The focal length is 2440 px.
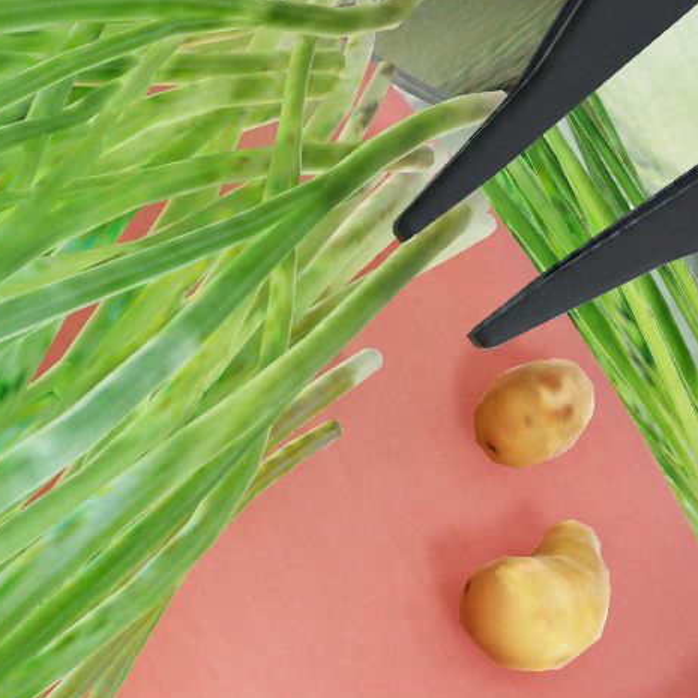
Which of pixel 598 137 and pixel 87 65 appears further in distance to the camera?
pixel 598 137

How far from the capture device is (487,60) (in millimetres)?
690

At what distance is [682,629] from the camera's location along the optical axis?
1.668ft

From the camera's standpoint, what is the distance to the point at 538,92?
370mm

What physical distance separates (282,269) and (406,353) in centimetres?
8.8

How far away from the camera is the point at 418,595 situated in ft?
1.448

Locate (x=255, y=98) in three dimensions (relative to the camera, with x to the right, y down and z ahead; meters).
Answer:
(-0.017, -0.045, 0.440)

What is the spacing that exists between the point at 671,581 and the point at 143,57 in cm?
17.5

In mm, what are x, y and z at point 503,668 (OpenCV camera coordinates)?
(28, 59, 450)

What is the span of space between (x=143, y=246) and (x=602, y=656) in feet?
0.473

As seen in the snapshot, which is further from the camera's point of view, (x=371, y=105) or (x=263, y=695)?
(x=371, y=105)

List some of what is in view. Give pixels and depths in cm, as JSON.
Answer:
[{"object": "curved yellow-tan food", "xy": [527, 596], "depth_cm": 43.7}]

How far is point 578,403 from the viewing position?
49.0 centimetres

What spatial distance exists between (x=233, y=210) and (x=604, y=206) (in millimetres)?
369

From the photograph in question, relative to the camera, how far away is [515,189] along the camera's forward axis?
787 mm

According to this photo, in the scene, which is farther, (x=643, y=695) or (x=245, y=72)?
(x=643, y=695)

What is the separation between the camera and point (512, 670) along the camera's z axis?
0.452 metres

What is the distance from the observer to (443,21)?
0.710 m
